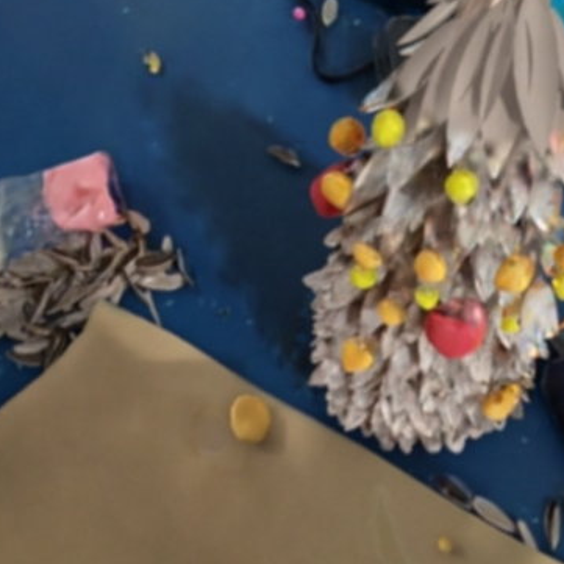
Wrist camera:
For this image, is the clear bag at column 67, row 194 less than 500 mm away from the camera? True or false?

true

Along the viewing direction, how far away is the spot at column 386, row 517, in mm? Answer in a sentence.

The z-distance from the camera to the spot at column 386, row 517 is 205 mm.

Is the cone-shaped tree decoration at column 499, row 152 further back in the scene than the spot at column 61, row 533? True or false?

false

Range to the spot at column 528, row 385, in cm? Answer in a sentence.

The depth of the spot at column 528, row 385 is 17.7 cm.

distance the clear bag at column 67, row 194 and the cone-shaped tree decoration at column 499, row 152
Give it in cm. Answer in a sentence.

From the clear bag at column 67, row 194 to the cone-shaped tree decoration at column 499, row 152 it is 25.9 cm.

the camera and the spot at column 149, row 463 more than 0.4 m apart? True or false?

false

